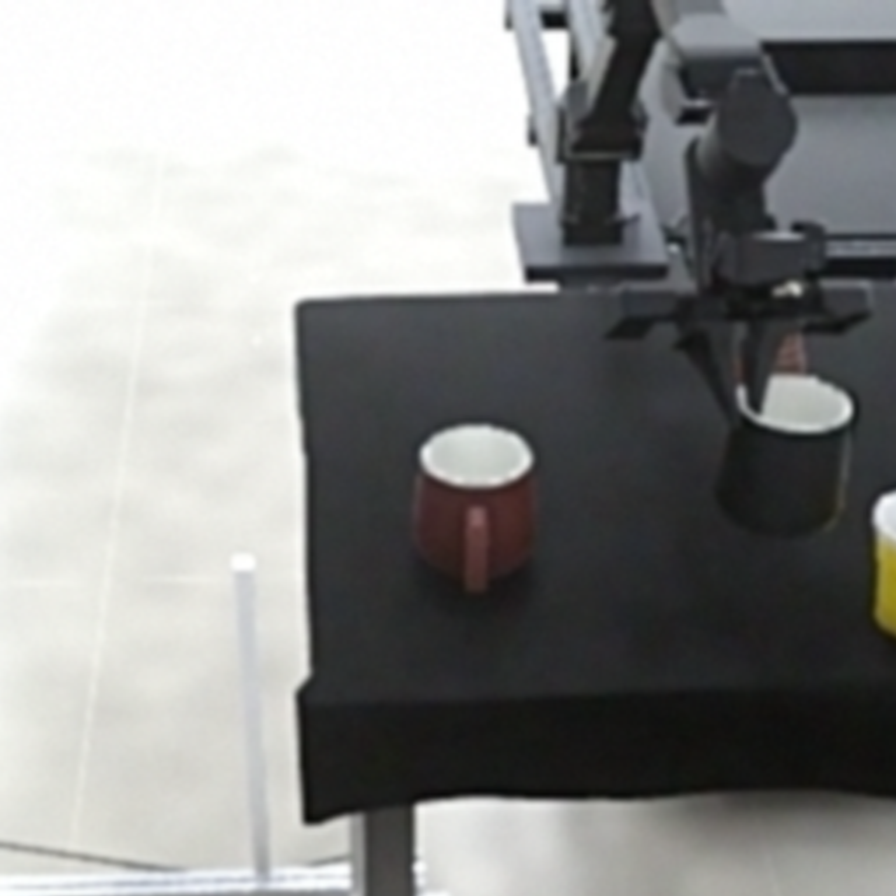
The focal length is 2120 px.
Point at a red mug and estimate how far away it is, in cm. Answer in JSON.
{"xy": [491, 519], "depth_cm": 153.8}
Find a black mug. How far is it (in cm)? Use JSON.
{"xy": [768, 456], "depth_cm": 149.6}
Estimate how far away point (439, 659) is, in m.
1.503
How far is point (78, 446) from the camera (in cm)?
313.7
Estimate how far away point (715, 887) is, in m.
2.416
